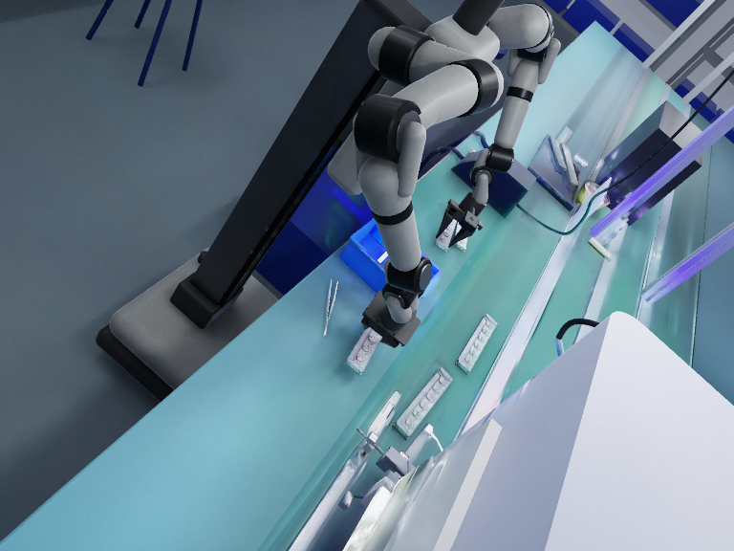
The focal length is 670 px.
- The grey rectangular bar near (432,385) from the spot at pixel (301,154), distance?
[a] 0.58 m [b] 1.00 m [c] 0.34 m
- a
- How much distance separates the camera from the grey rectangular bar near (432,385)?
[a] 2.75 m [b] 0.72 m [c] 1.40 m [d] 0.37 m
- c
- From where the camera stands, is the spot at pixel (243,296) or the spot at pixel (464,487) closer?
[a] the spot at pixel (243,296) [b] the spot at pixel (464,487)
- b
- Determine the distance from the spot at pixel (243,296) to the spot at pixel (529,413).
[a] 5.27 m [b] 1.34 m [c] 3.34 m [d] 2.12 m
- b
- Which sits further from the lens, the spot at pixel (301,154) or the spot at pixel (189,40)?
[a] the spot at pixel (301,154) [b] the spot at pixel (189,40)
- b
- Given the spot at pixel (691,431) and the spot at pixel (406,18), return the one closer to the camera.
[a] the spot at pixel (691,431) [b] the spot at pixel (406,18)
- a
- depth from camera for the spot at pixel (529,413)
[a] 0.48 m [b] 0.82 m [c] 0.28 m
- b
